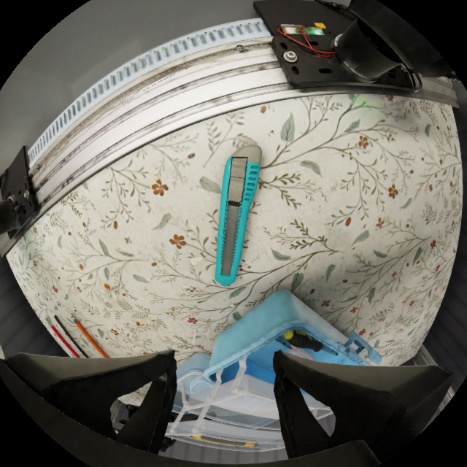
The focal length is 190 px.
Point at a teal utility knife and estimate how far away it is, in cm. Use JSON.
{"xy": [239, 166], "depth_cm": 16.8}
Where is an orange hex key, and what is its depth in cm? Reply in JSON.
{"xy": [84, 333], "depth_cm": 27.9}
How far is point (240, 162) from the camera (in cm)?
16.7
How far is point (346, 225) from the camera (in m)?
0.198
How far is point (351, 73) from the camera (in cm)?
12.3
